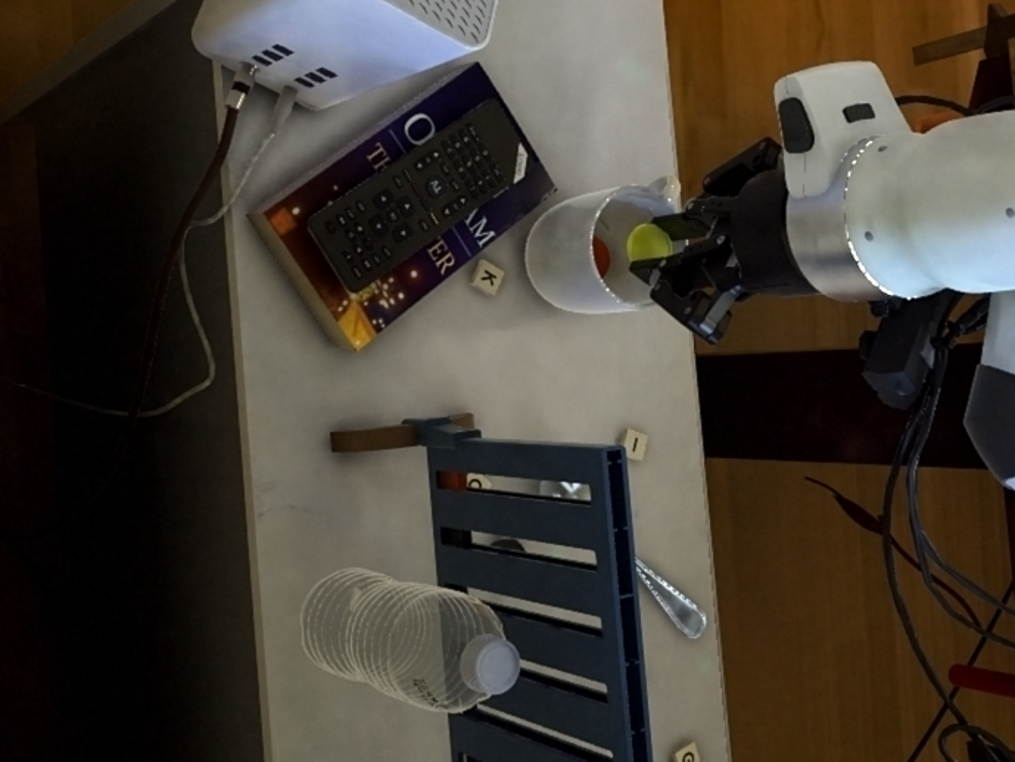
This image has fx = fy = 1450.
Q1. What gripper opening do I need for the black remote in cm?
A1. 5.5cm

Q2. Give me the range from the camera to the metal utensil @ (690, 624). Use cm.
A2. 107.4cm

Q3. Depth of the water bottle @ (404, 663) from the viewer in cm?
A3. 79.2cm

